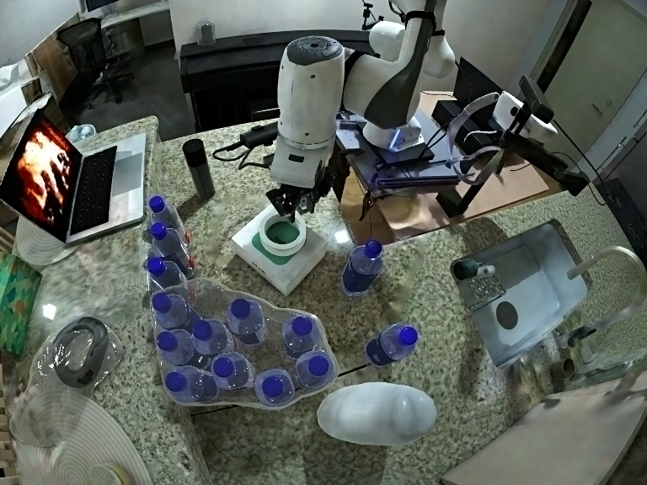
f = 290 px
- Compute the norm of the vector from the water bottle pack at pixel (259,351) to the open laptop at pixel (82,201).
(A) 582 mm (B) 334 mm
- A
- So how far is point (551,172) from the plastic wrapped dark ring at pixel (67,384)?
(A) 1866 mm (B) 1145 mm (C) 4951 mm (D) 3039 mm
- B
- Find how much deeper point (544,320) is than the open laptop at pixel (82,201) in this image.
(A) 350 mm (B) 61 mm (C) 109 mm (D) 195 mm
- A
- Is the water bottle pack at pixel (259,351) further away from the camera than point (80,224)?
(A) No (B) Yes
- A
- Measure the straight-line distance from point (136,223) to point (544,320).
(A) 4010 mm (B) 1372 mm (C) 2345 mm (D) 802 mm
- B
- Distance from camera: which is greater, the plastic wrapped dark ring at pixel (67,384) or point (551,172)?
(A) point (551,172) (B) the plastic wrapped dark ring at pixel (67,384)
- A
